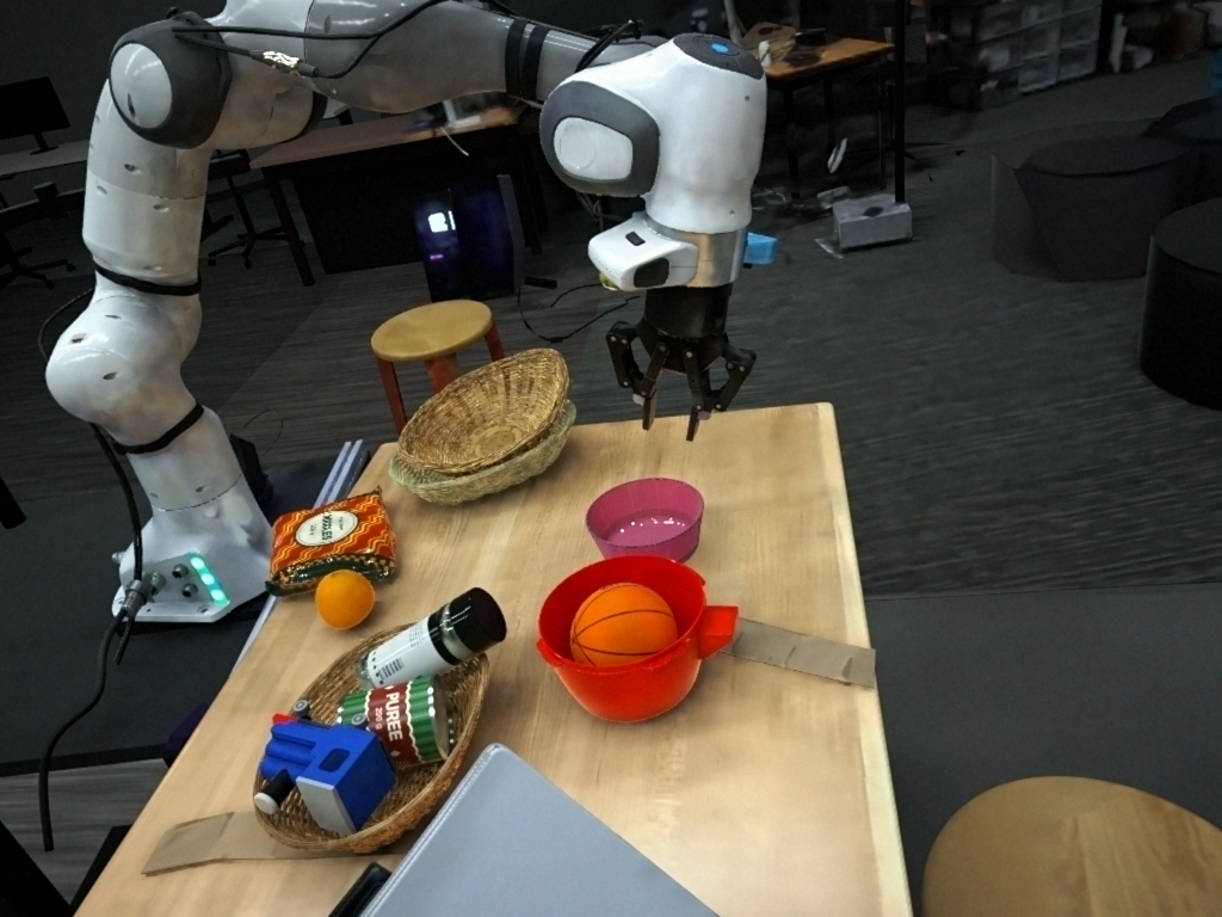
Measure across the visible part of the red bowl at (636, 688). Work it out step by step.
True size: about 14.2 cm
Opposite edges: (574, 696), (684, 565)
Size in the image = sqrt((684 - 574)^2 + (696 - 565)^2) = 171 px
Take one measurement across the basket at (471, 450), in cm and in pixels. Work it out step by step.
True size: about 21.1 cm
Opposite edges: (398, 453), (569, 383)
Size in the image = sqrt((569 - 398)^2 + (453 - 383)^2) = 185 px
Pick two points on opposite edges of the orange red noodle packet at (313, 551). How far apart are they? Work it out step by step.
True size: about 13.0 cm
Opposite edges: (269, 564), (392, 529)
Size in the image = sqrt((392 - 269)^2 + (564 - 529)^2) = 128 px
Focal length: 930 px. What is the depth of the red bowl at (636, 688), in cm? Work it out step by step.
Distance from the camera = focal length * true size / size in the image = 930 * 14.2 / 171 = 77.2 cm
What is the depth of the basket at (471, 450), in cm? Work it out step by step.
Distance from the camera = focal length * true size / size in the image = 930 * 21.1 / 185 = 106.1 cm
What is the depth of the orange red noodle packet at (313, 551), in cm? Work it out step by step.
Distance from the camera = focal length * true size / size in the image = 930 * 13.0 / 128 = 94.5 cm
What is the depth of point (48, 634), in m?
1.220
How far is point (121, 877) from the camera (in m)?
0.707
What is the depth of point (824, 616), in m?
0.817
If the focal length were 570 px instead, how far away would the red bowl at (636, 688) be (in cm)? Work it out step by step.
Distance from the camera = focal length * true size / size in the image = 570 * 14.2 / 171 = 47.3 cm
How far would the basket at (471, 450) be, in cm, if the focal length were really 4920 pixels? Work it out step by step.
Distance from the camera = focal length * true size / size in the image = 4920 * 21.1 / 185 = 561.1 cm
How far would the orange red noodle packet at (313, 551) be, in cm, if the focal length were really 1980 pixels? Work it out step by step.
Distance from the camera = focal length * true size / size in the image = 1980 * 13.0 / 128 = 201.1 cm
